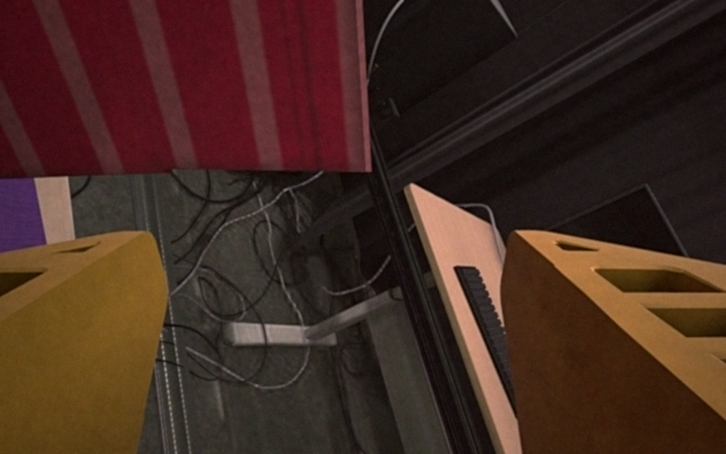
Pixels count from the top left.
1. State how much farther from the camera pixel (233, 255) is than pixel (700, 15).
~0.4 m.
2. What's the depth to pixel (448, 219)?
~1.4 m.
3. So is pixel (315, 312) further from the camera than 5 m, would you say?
No.
